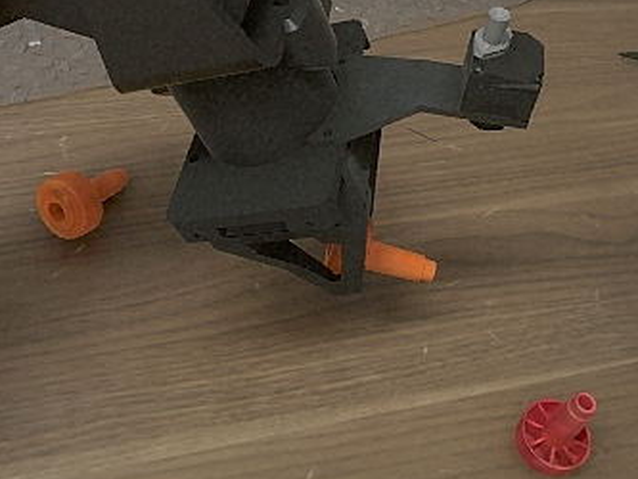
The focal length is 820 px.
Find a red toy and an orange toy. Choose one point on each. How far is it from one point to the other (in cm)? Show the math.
Red toy: at (554, 437), depth ≈ 38.0 cm
Orange toy: at (397, 261), depth ≈ 37.7 cm
Gap in the image plane ≈ 11.0 cm
Depth gap = 38.0 - 37.7 = 0.3 cm
Straight-line distance = √(gap in the image plane² + depth gap²) = √(11.0² + 0.3²) = 11.0 cm
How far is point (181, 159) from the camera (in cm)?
47.7
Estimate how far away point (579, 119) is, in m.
0.561
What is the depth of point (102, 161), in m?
0.466
